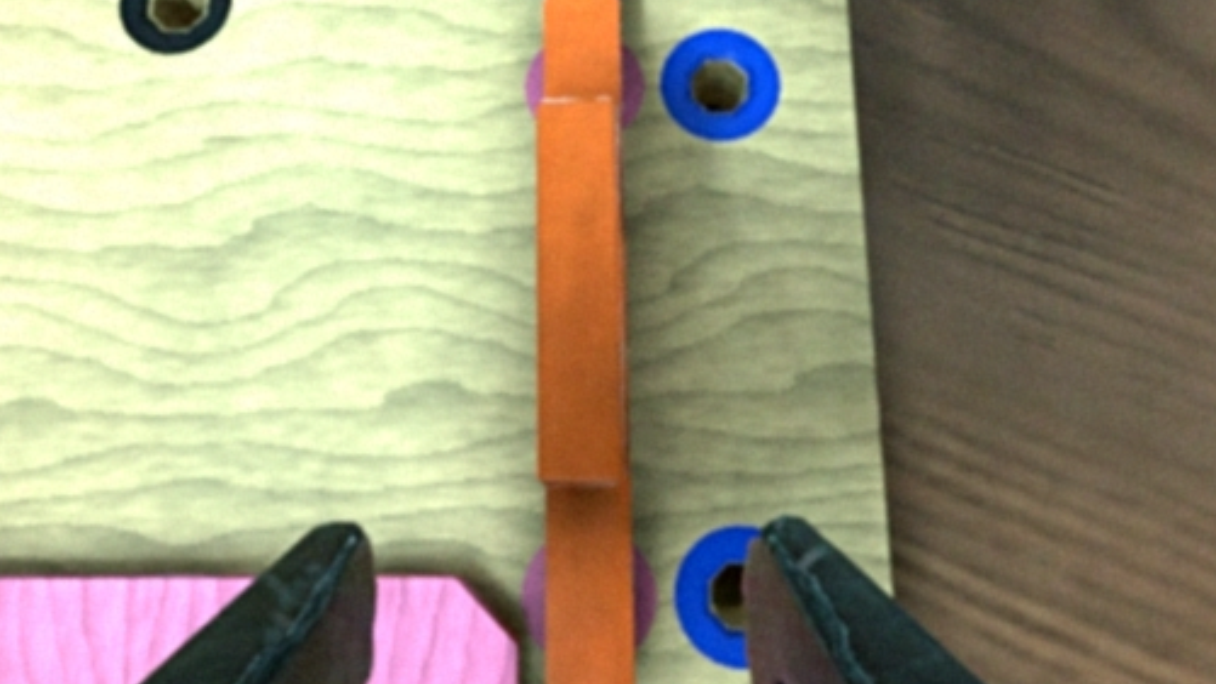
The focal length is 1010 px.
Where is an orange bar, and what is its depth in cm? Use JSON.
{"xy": [598, 617], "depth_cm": 13.7}
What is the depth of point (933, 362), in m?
0.235
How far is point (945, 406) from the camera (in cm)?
23.3
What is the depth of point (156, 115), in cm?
16.9
